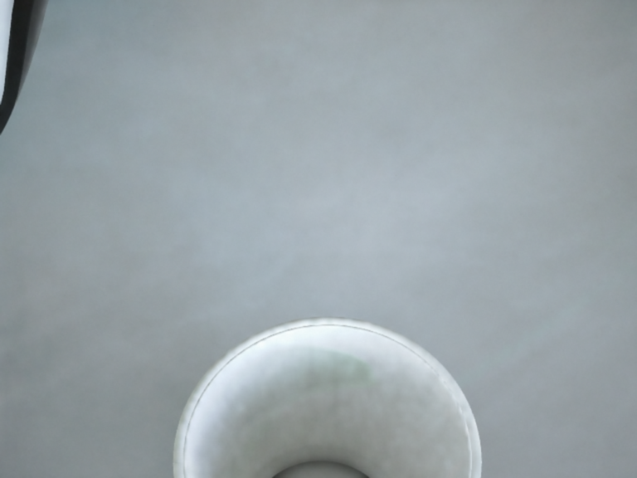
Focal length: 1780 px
[request] what's the real distance pixel (433, 251) to pixel (588, 76)
[reply] 91mm
[request] Please tell me the depth of pixel (433, 251) as seen from the camera.
[reply] 639mm
[request] camera to pixel (0, 268) distance pls
[reply] 635mm
[request] Can you tell how far pixel (350, 403) is from the camera?
[reply] 563mm
